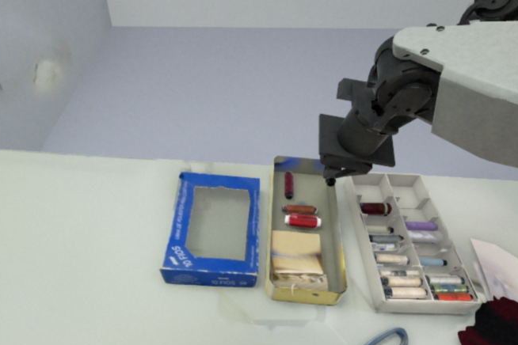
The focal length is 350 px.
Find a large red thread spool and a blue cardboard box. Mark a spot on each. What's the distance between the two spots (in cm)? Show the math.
Large red thread spool: at (299, 221), depth ≈ 57.6 cm
Blue cardboard box: at (230, 204), depth ≈ 57.4 cm
Gap in the image plane ≈ 11.9 cm
Depth gap = 57.6 - 57.4 = 0.2 cm
Total distance = √(gap in the image plane² + depth gap²) = √(11.9² + 0.2²) = 11.9 cm
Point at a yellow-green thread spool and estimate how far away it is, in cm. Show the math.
Position in the image: (461, 290)
Opposite edges: (430, 289), (468, 289)
Size in the image = 468 - 430 = 38 px
True size ≈ 5.6 cm
Distance from the camera = focal length × true size / size in the image = 350 × 5.6 / 38 = 51.6 cm
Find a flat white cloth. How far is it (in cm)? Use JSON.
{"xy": [509, 282], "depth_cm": 53.8}
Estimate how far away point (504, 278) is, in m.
0.541
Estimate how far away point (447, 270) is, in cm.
55.0
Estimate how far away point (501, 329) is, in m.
0.476
